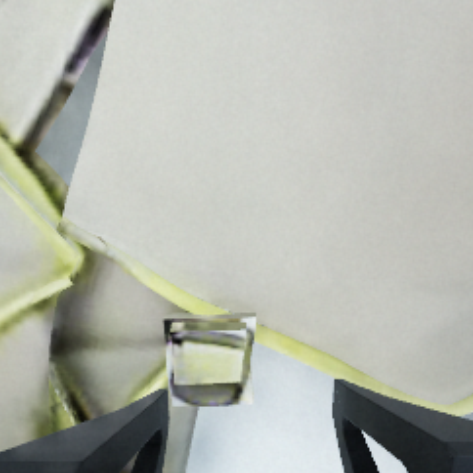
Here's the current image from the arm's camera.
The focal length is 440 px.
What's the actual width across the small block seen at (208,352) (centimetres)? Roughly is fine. 4 centimetres
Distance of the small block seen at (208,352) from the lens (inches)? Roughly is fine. 8 inches
